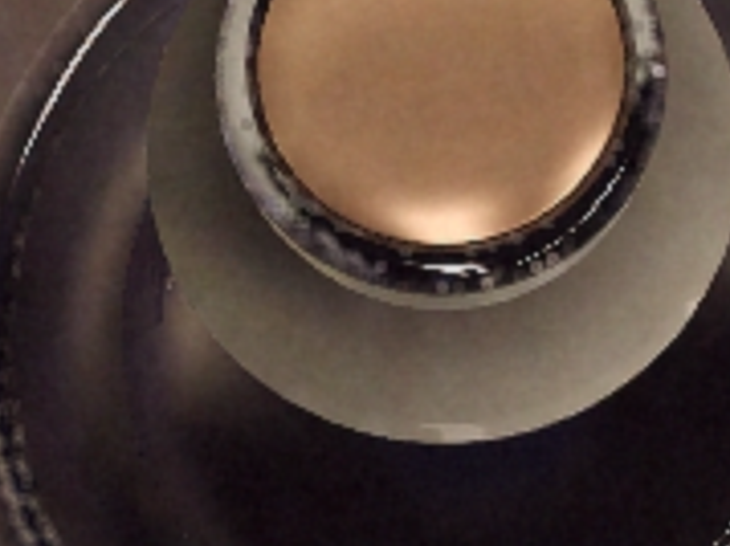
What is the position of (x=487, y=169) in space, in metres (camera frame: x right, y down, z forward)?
(0.012, -0.010, 0.150)

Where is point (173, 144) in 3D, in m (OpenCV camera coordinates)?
(-0.022, -0.015, 0.182)

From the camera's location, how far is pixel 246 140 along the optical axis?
0.154 meters

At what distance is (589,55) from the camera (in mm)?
152

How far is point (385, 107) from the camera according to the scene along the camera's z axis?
15.1 cm

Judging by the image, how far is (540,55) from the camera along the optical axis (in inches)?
5.97

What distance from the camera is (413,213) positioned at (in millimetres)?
151

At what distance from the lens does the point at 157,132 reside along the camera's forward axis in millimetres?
183

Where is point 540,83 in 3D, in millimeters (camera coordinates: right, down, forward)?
(18, -19, 151)

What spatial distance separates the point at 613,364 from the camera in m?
0.173

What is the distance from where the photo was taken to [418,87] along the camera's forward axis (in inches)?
5.96

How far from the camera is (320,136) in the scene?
15.2 cm
